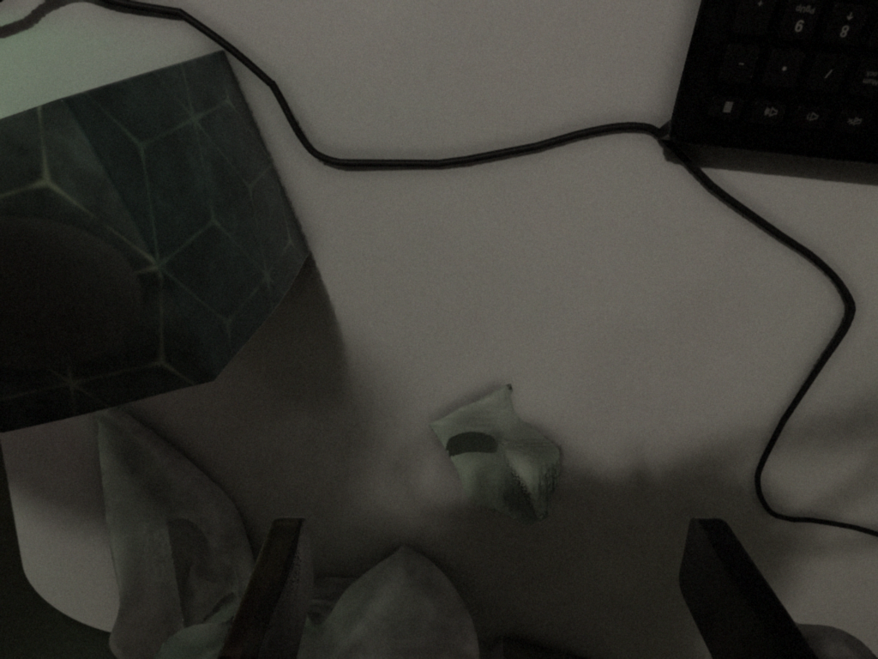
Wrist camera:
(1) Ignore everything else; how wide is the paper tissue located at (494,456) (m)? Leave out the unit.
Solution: 0.063
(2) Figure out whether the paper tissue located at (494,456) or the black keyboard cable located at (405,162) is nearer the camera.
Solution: black keyboard cable
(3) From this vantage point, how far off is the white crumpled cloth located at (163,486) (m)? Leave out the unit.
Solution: 0.417
